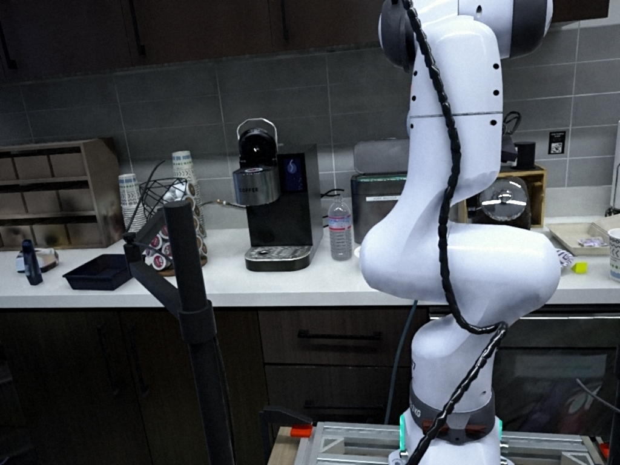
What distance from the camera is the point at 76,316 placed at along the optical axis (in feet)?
4.396

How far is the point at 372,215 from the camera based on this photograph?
1470mm

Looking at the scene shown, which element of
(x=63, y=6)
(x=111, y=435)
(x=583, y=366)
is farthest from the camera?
(x=111, y=435)

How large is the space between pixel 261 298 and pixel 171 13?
2.808 ft

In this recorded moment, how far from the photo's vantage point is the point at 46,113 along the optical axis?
1811 millimetres

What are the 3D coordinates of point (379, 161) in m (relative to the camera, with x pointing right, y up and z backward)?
(0.236, 0.240, -1.540)

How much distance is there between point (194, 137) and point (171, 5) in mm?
526

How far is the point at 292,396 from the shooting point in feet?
4.294

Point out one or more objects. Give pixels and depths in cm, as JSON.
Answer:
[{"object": "coffee pod holder", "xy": [169, 191], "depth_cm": 142.6}, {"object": "dark navy tray", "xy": [109, 274], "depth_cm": 143.2}, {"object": "coffee maker", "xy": [292, 181], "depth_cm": 136.8}, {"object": "clear plastic water bottle", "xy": [336, 233], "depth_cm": 135.0}, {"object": "teal power cable", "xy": [395, 362], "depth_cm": 113.6}, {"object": "drip tray", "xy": [300, 260], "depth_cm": 132.8}]

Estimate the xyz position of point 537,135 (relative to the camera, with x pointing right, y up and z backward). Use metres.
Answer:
(0.779, 0.330, -1.562)

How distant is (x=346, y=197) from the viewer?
1.729 meters

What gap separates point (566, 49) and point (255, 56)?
101.6cm

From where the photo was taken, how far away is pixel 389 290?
0.621 m

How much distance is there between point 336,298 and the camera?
1.183 metres

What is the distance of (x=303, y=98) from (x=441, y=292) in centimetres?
121.5

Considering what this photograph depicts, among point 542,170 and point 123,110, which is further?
point 123,110

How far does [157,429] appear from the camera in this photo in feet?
4.674

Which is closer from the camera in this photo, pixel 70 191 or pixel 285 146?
pixel 285 146
